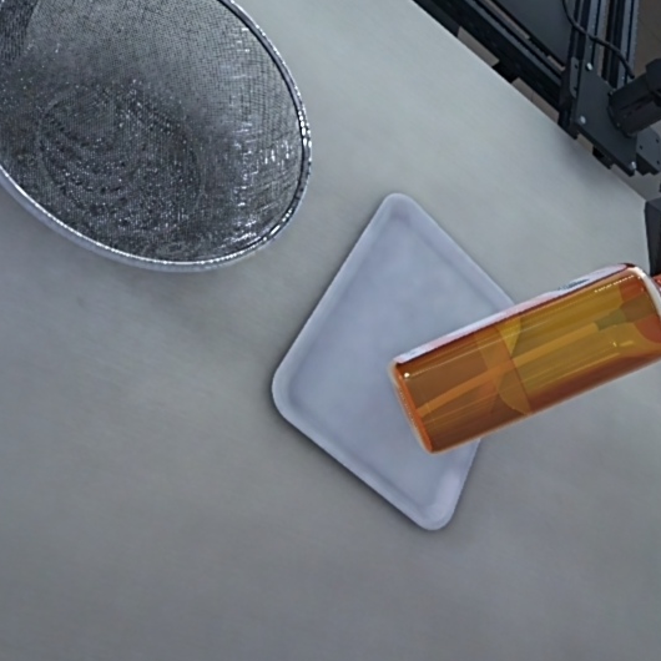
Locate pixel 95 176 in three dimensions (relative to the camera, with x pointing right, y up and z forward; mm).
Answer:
(-158, 103, 412)

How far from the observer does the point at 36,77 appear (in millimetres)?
421

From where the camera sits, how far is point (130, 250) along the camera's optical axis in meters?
0.425

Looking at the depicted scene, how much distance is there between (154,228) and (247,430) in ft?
0.512

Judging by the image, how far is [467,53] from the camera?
713mm

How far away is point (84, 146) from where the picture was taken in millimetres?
426

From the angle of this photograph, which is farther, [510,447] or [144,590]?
[510,447]

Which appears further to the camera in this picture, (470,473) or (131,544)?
(470,473)

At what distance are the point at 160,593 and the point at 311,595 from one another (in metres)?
0.108

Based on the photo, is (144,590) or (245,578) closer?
(144,590)

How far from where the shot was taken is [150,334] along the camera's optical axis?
41.7 cm

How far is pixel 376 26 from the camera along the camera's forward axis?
2.080 ft

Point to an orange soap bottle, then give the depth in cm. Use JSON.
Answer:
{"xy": [604, 346], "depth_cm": 42.9}

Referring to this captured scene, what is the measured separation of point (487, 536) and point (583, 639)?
0.482ft

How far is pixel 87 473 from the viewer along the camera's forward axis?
1.224 feet

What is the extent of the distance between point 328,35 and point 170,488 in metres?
0.445

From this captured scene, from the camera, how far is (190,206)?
1.507 feet

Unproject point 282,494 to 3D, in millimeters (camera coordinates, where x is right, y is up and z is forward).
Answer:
(-34, -117, 439)
